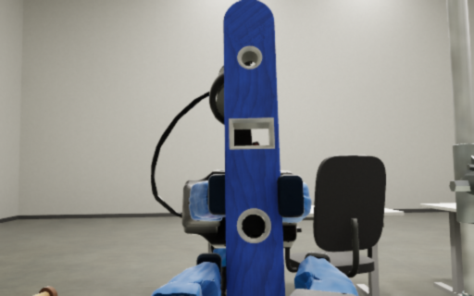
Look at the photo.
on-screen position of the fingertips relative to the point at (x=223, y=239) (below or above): below
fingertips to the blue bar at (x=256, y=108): right by 0.005 m, then up by 0.069 m, then forward by 0.016 m
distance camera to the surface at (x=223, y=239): 0.235 m
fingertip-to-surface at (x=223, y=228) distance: 0.067 m
